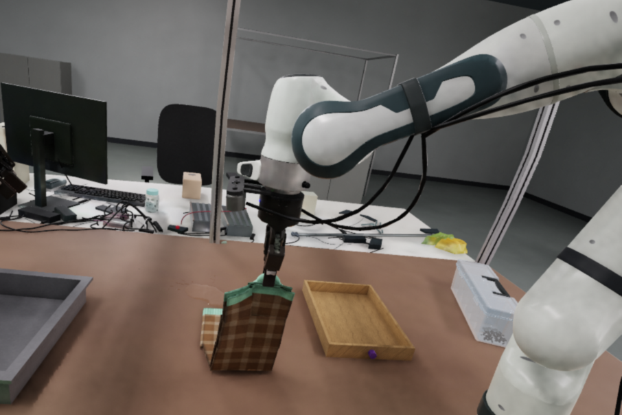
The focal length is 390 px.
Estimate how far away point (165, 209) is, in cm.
182.3
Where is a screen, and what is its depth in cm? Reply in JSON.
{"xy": [77, 132], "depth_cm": 156.4}
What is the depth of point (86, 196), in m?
1.803
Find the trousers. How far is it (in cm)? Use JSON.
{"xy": [228, 328], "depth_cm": 77.5}
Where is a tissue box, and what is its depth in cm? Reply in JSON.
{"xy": [189, 182], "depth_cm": 199.6}
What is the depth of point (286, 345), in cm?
98.3
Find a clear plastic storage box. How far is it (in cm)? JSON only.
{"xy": [491, 310], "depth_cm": 108.0}
